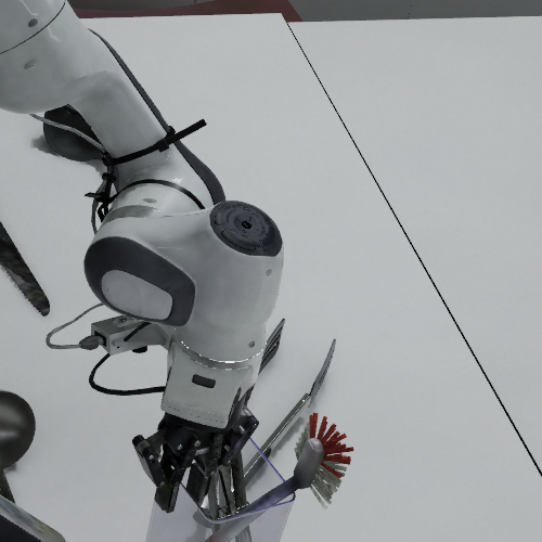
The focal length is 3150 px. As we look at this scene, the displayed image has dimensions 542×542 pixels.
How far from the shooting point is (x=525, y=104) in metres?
4.019

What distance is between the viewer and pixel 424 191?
12.557ft

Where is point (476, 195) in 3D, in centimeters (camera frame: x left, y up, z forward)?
(-25.0, 9.2, 384.4)

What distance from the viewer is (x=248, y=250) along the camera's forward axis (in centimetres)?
284.2

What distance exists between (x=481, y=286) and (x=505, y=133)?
321 mm

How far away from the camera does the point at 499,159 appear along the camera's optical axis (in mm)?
3913

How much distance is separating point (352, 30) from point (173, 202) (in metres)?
1.189

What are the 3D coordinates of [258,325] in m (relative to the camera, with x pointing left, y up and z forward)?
(0.011, -0.050, 2.897)

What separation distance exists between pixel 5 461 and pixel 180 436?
0.352 metres

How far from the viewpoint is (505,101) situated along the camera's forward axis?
4016 mm

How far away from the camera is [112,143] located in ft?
9.662

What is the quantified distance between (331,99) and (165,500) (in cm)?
99.6

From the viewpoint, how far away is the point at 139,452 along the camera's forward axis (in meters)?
3.003

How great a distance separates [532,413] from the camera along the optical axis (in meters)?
3.544
